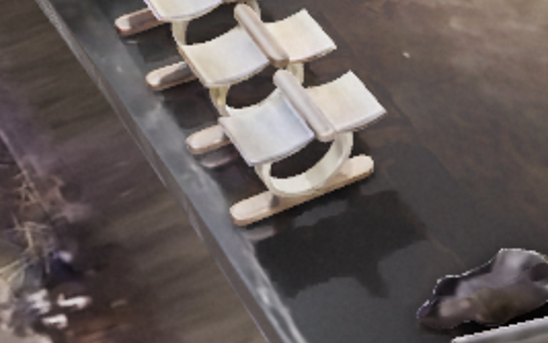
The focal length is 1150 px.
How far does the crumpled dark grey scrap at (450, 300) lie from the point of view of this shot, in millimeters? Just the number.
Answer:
845
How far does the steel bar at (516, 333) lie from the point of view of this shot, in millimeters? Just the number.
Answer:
817
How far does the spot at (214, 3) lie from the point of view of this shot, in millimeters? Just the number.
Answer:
989
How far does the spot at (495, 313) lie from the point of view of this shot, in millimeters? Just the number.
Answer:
842
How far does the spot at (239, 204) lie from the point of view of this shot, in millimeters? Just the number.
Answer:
930
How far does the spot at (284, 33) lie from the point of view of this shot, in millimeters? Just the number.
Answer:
968
